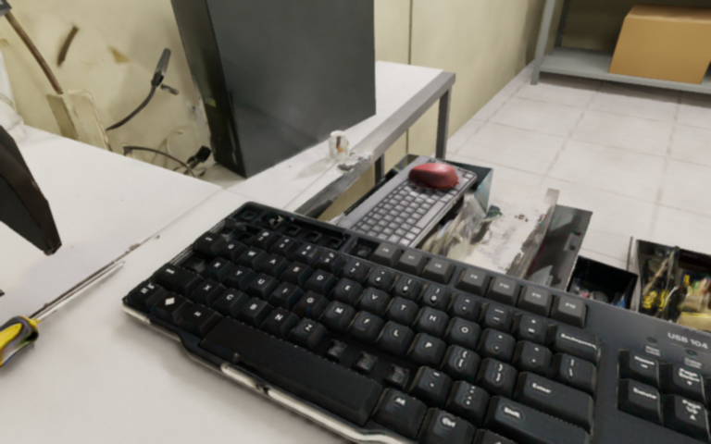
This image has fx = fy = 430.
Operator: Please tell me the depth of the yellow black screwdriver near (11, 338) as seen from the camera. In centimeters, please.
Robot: Roughly 25.8 cm from the viewpoint.
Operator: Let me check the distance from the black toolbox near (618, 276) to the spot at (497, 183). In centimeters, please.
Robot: Estimated: 45.2 cm.
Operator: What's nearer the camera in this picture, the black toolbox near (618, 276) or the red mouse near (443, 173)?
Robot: The red mouse, I think.
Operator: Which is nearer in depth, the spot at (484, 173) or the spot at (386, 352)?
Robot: the spot at (386, 352)
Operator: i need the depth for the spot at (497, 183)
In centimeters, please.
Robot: Approximately 103.6 cm.
